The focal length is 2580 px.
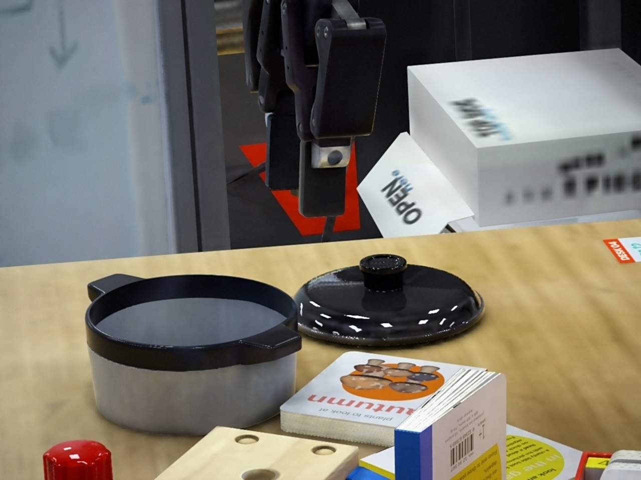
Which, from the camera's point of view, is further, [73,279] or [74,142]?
[74,142]

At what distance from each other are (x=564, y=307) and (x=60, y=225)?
76.3 cm

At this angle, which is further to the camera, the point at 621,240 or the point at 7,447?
the point at 621,240

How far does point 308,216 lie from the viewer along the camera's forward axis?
1.24 meters

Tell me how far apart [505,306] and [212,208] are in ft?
2.29

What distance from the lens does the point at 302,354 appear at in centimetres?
158.7

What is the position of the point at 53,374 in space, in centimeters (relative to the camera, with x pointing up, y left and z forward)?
(-8.2, 16.2, 156.9)

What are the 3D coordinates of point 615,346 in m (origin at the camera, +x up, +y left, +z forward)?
(-0.065, -0.181, 1.583)

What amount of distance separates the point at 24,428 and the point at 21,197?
81.6cm

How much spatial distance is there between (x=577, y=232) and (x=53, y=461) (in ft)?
2.95

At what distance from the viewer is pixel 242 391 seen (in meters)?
1.47

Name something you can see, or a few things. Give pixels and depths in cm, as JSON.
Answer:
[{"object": "book", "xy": [628, 455], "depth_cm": 116.7}, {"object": "gray toy pot", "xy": [186, 368], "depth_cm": 145.4}]

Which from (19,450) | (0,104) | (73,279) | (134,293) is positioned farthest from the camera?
(0,104)

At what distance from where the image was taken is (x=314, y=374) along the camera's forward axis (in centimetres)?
155.5

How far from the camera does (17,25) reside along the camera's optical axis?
7.353 feet

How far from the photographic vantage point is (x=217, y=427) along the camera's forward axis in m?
1.17

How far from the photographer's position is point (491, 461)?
1.28 meters

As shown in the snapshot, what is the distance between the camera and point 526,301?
1.67 metres
